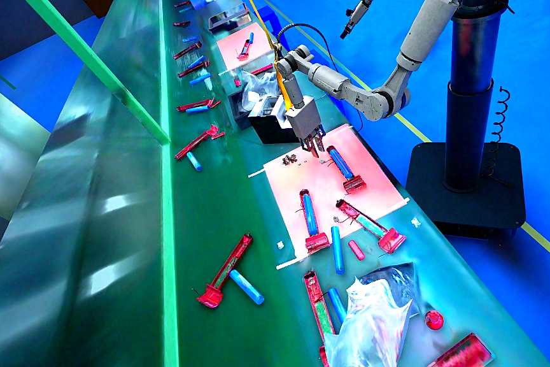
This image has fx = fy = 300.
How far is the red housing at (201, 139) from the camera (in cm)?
142.2
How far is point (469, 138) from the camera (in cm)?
121.9
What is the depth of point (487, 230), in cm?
148.7
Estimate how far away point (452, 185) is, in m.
1.48
